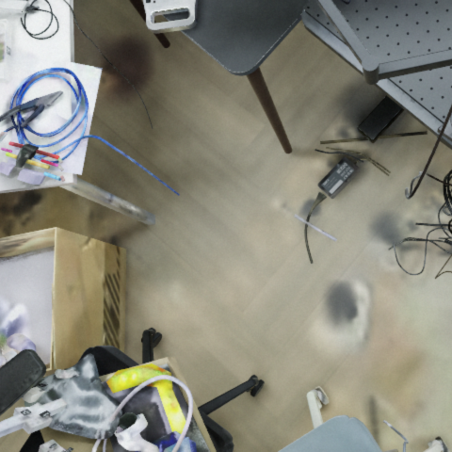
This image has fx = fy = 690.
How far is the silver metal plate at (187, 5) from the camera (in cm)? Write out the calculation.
True span ~ 13.1 cm
Edges: (146, 16), (196, 16)
Span in pixels = 196 - 146 = 50 px
Distance from the camera = focal length * true span / span in pixels = 690 * 13.1 / 50 = 180.8 cm
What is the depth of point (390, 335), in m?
2.247
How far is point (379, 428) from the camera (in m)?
2.207
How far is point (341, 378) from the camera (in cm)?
225.2
